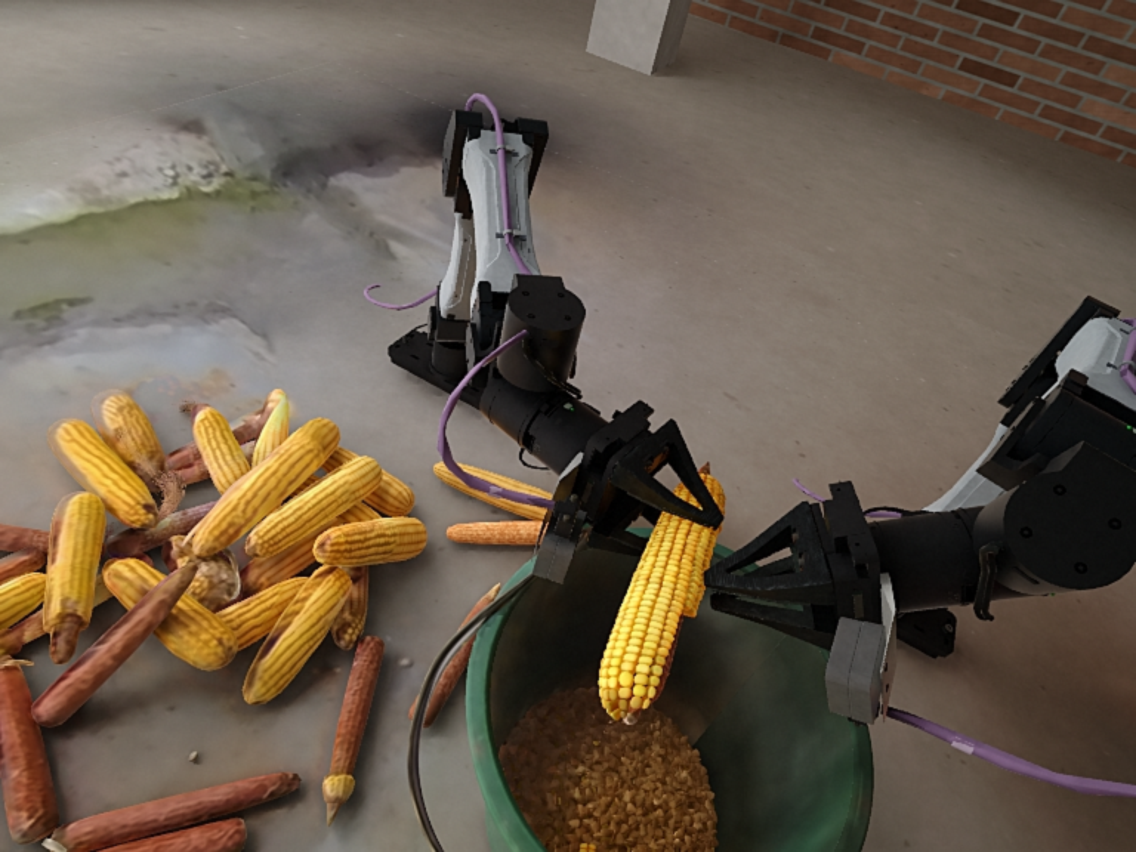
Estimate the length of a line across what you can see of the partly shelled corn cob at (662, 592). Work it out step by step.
Physical span ~ 14.2 cm
Opposite edges: (614, 720), (690, 520)
Apparent span = sqrt((690 - 614)**2 + (720 - 520)**2) = 214 px
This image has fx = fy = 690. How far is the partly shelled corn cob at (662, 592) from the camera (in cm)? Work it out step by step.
Distance from the camera = focal length * physical span / apparent span = 690 * 14.2 / 214 = 45.8 cm
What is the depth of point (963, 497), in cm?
71.3
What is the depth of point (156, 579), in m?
0.693
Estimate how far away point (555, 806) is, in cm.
65.4
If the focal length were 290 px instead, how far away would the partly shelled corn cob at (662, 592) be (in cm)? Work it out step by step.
Distance from the camera = focal length * physical span / apparent span = 290 * 14.2 / 214 = 19.2 cm
